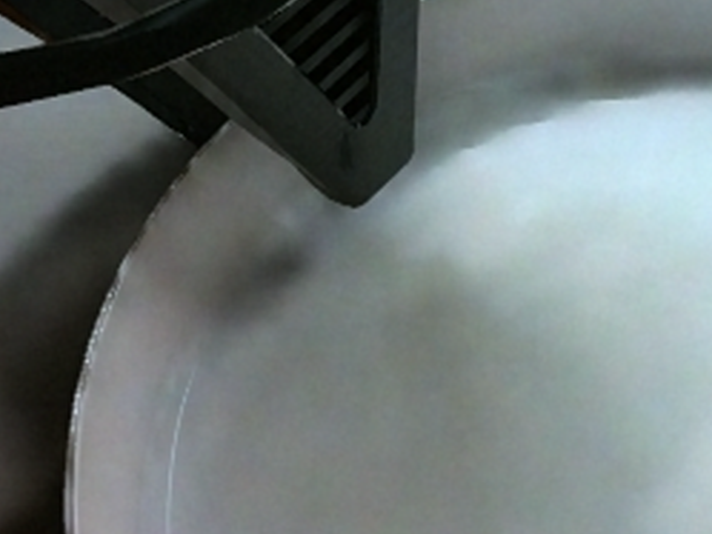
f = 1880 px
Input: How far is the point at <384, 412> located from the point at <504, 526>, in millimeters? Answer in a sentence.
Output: I'd say 26 millimeters.
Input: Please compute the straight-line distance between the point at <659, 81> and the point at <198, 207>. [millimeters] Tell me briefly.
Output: Looks like 84 millimeters.
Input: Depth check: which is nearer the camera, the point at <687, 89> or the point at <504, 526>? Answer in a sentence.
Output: The nearer one is the point at <504, 526>.
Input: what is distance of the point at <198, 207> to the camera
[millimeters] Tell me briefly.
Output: Depth: 294 millimeters.
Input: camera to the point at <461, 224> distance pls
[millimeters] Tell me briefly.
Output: About 306 millimeters.
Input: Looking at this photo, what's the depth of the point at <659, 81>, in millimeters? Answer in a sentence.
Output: That's 320 millimeters.
